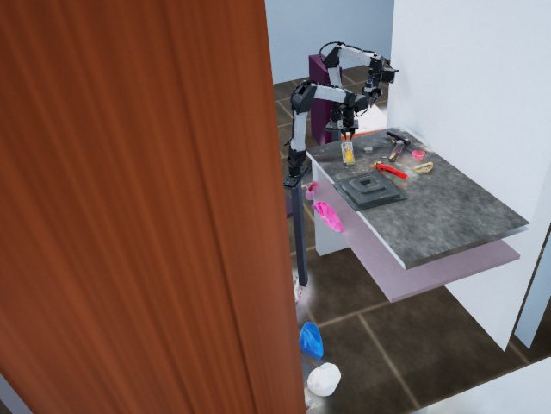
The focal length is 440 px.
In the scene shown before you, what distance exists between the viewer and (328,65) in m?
2.416

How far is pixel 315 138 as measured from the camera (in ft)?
13.356

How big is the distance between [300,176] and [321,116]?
1.712m

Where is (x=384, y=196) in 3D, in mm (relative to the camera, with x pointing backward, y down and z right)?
(-1994, -48, 490)

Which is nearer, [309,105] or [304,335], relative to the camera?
[309,105]

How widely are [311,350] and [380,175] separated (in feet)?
3.072

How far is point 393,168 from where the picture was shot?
7.000 ft

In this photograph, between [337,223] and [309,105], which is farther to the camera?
[337,223]

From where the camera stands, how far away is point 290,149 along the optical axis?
84.16 inches

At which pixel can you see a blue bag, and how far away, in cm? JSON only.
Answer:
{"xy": [312, 348], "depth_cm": 222.8}

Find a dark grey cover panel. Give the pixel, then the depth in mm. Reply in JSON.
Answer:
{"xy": [362, 193], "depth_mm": 2010}

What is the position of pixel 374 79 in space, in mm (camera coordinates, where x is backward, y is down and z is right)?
(-2383, -683, 530)

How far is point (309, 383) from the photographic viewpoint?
6.861 ft

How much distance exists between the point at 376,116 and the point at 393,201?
2127 mm

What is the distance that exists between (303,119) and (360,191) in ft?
1.372

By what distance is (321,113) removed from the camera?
3.742 metres

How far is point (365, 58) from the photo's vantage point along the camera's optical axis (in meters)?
2.338

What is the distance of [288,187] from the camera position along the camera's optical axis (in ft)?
7.011
